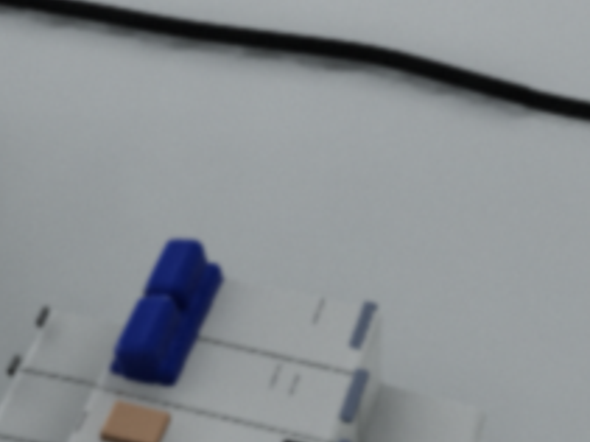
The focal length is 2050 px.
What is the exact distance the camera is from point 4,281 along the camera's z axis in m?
0.495

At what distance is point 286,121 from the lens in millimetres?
545

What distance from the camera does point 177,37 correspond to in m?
0.571

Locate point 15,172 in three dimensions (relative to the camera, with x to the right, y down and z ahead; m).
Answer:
(-0.072, -0.013, 0.525)

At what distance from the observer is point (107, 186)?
0.523m

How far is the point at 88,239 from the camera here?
507mm

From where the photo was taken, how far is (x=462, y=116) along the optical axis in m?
0.551

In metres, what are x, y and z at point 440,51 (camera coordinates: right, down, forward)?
(0.041, -0.047, 0.572)

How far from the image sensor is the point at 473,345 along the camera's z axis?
485 mm

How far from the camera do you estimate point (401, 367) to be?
1.570ft

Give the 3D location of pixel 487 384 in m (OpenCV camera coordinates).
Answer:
(0.045, 0.038, 0.476)

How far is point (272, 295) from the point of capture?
395 mm
